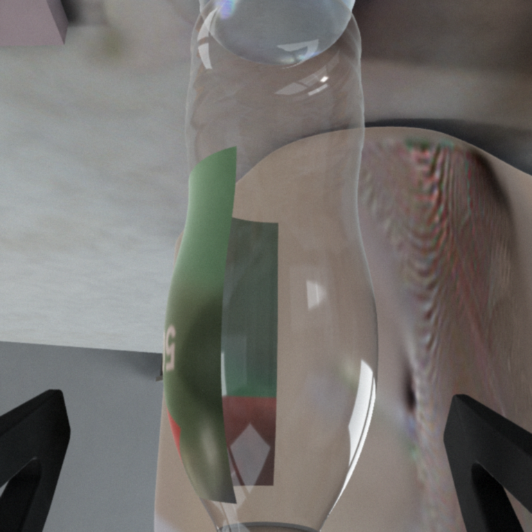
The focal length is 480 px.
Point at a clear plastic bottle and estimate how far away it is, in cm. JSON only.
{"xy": [309, 315], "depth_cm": 11.6}
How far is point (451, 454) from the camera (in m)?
0.110
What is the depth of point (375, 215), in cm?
24.1
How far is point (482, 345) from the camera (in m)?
0.230
